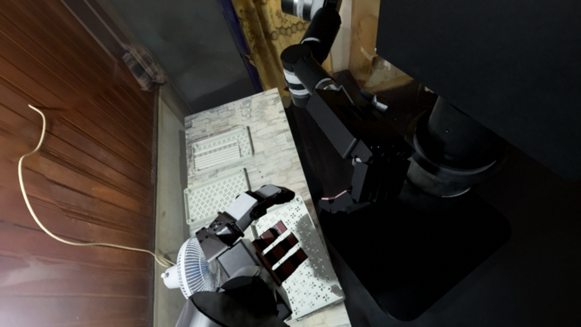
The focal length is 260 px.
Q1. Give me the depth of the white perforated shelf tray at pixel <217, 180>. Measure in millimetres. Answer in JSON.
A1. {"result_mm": 1097}

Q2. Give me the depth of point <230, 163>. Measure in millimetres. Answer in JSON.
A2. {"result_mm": 1118}

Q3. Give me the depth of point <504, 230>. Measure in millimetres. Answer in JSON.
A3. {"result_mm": 1009}

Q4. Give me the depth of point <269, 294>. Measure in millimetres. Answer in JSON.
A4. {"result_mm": 204}

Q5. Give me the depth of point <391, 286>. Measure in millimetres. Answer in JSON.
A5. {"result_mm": 994}

